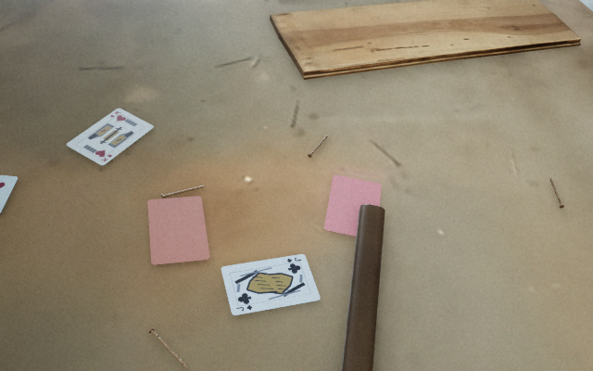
(1) depth from camera for the jack playing card @ (x=253, y=282)
Measure in mm. Use a full sentence.
Solution: From the lens, the jack playing card @ (x=253, y=282) is about 594mm away.
(2) Tell me the distance from the viewpoint to the light wooden plank @ (x=416, y=44). Measure in mm. Use a full sentence.
Solution: The distance between the lens and the light wooden plank @ (x=416, y=44) is 919mm.
(3) Who is nearer to the camera, the pink playing card @ (x=173, y=226) or the spot at pixel (x=181, y=138)? Use a full sentence.
Solution: Of the pink playing card @ (x=173, y=226) and the spot at pixel (x=181, y=138), the camera is closer to the pink playing card @ (x=173, y=226).
(4) What is the distance between the pink playing card @ (x=173, y=226) and the jack playing card @ (x=253, y=282), measured point to point, in mm? Use a full sentence.
Solution: In the real scene, the pink playing card @ (x=173, y=226) and the jack playing card @ (x=253, y=282) are separated by 106mm, point to point.
(5) Given the spot at pixel (x=264, y=308) and the spot at pixel (x=492, y=83), return the one farther from the camera. Use a full sentence.
Solution: In terms of distance to the camera, between the spot at pixel (x=264, y=308) and the spot at pixel (x=492, y=83) the larger belongs to the spot at pixel (x=492, y=83).
(6) From where this photo was taken, how far away is the spot at pixel (x=363, y=300), in mm? Use a full sentence.
Solution: Seen from the camera, the spot at pixel (x=363, y=300) lies at a depth of 569mm.
